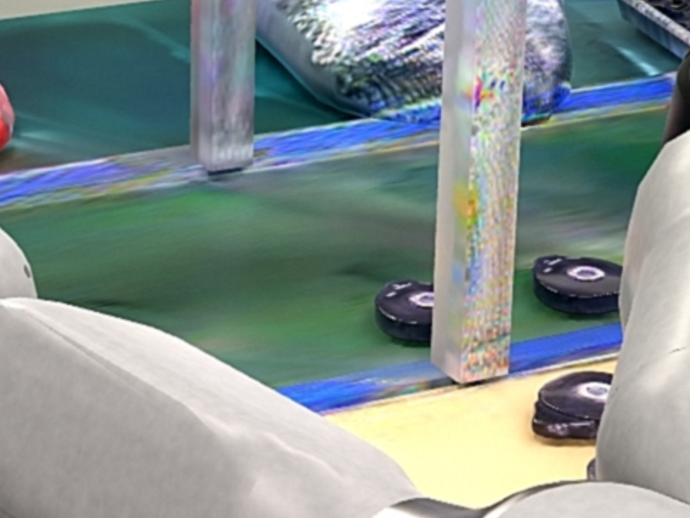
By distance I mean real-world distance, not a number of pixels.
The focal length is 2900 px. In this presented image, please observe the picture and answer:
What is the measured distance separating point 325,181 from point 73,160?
196 millimetres

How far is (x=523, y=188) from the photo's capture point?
2.190 m

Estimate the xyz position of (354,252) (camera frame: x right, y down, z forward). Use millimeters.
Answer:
(7, -5, 2059)

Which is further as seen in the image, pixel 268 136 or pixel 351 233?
pixel 268 136

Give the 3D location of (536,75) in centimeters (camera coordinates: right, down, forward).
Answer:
(15.3, -14.7, 231.9)

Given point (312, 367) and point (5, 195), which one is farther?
point (5, 195)

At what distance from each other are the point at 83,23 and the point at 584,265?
714mm

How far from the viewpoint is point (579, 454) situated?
1749 mm

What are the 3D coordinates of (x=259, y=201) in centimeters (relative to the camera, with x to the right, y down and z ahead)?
(-6.3, -4.3, 215.1)

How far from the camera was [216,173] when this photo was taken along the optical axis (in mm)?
2201

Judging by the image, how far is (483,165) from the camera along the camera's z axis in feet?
5.846

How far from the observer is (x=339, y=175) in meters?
2.207

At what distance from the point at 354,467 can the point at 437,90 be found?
139.1 cm

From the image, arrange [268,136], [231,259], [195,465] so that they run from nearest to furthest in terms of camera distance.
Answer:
[195,465] → [231,259] → [268,136]

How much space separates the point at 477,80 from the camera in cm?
175.9

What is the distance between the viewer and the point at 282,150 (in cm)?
222.9

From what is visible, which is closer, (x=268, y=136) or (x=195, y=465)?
(x=195, y=465)

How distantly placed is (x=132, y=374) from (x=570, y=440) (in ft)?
2.831

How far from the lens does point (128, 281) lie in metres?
1.999

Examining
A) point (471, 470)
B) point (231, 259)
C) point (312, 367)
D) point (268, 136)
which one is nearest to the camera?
point (471, 470)

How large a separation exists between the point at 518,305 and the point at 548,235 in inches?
5.38

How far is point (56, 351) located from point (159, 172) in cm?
123.1

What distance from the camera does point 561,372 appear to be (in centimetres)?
186.2
